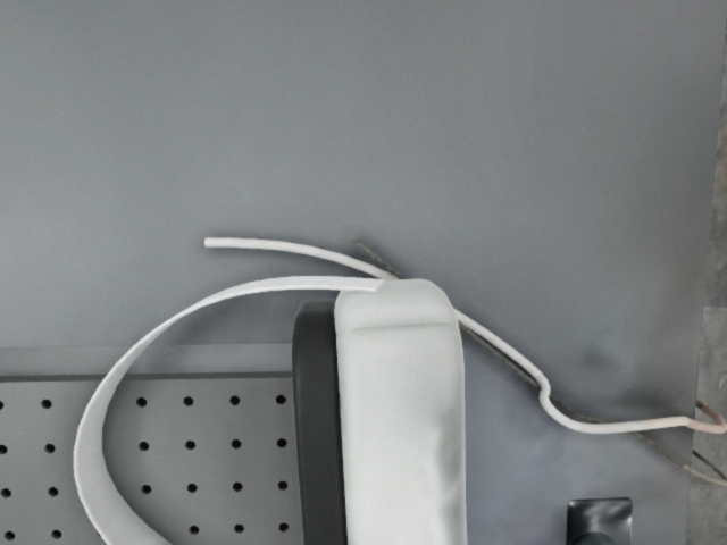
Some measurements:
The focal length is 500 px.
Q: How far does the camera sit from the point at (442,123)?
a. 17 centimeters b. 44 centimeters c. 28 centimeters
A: c
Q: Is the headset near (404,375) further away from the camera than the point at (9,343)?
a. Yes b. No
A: b
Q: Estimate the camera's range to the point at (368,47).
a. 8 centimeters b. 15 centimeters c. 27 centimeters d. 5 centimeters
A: c
